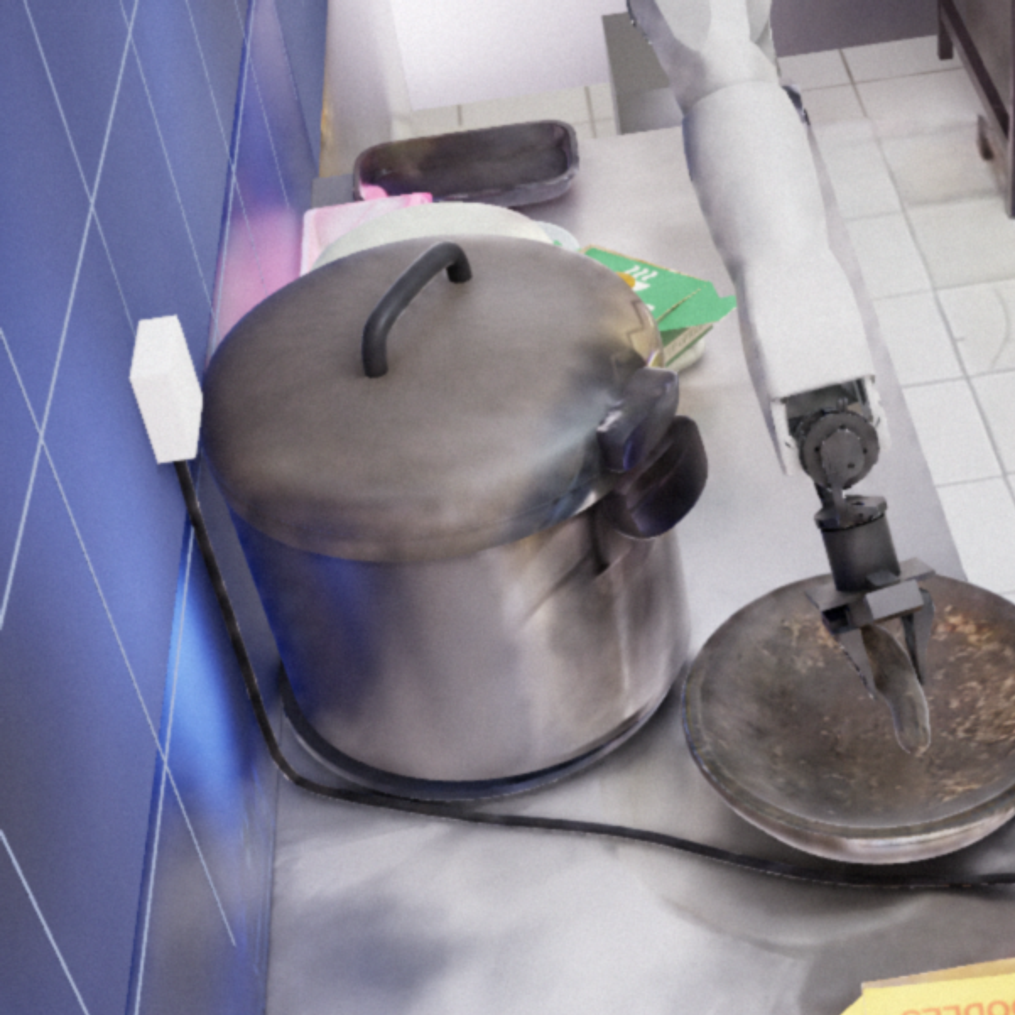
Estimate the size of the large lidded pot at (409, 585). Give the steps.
Actual size ~ 51.2 cm
Edge pixels: (389, 243), (556, 780)
Apparent size = sqrt((556 - 389)**2 + (780 - 243)**2) = 562 px
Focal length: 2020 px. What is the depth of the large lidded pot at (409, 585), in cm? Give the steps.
Distance = focal length * actual size / apparent size = 2020 * 51.2 / 562 = 184.0 cm
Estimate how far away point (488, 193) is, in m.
2.635
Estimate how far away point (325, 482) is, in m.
1.638
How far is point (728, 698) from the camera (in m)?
1.835
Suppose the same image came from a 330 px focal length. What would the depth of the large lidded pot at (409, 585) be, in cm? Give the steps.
Distance = focal length * actual size / apparent size = 330 * 51.2 / 562 = 30.1 cm
